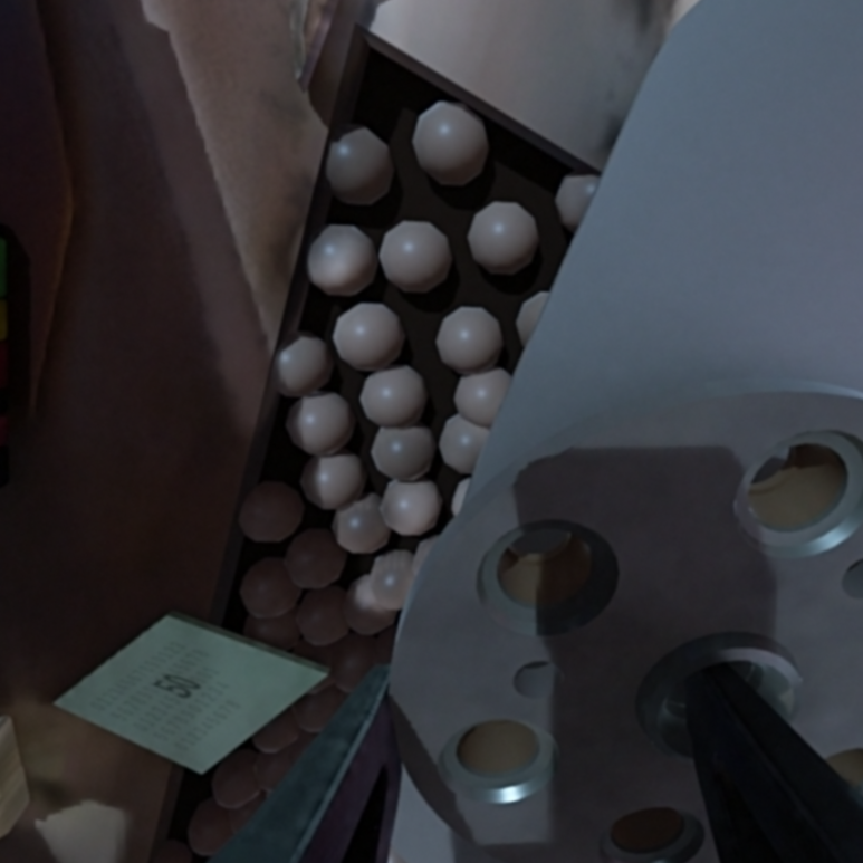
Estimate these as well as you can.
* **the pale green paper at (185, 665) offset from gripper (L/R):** 12 cm to the left.
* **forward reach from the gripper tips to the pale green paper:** 5 cm.
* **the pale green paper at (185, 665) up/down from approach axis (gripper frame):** 6 cm down.
